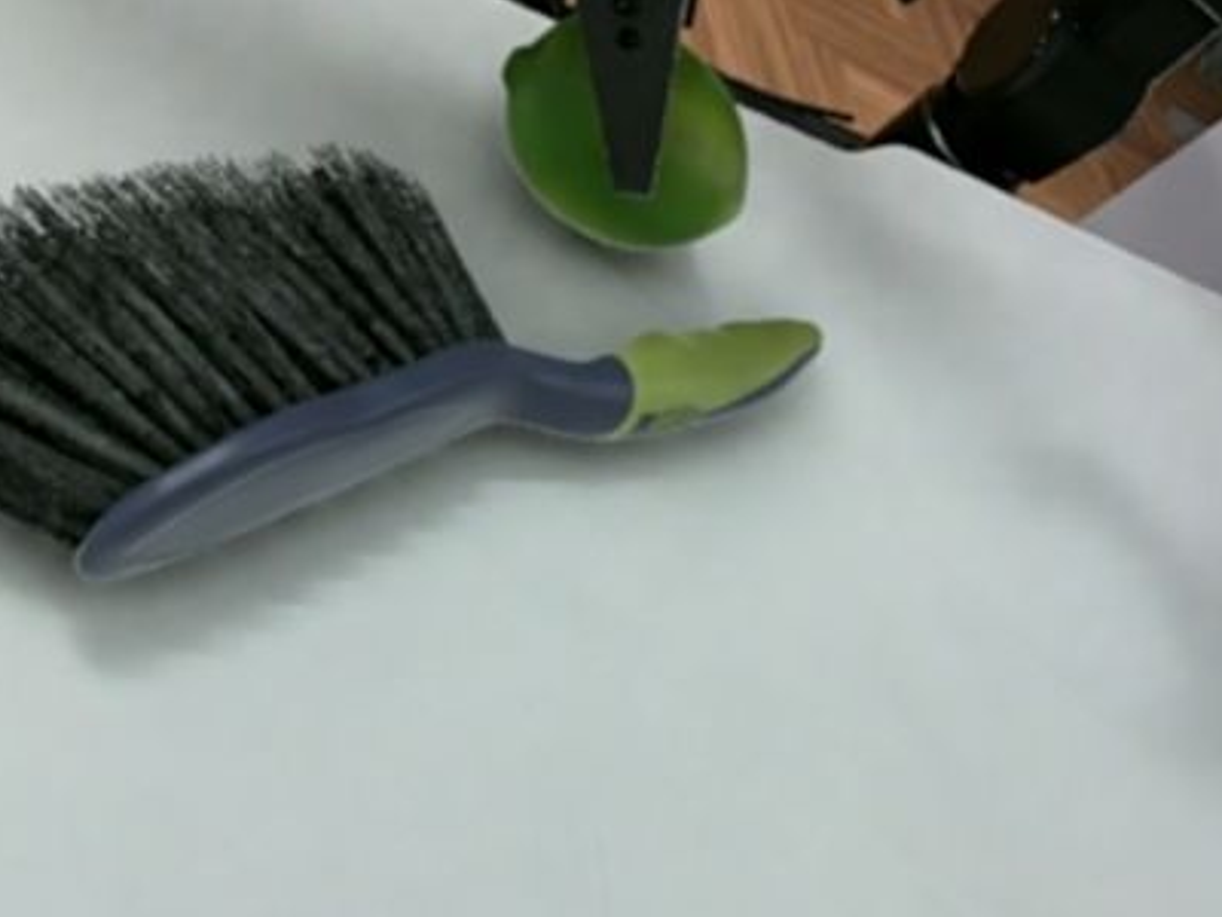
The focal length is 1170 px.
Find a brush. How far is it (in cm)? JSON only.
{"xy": [203, 414], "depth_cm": 22.5}
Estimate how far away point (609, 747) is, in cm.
29.3
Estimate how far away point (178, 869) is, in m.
0.223
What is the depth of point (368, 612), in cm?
27.3
